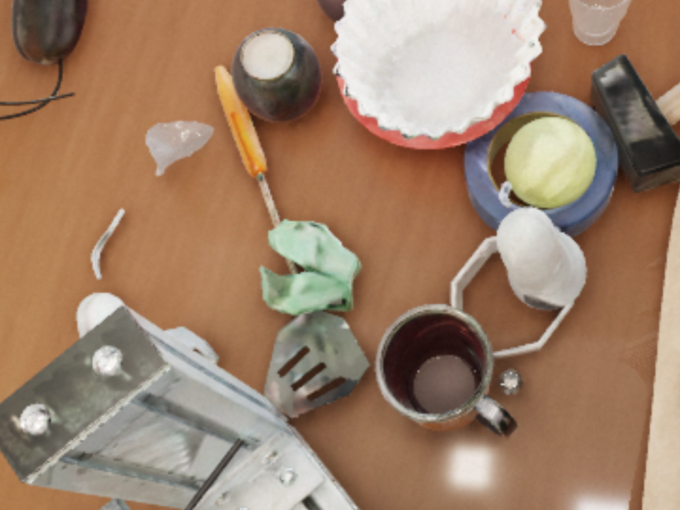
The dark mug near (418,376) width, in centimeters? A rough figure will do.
7
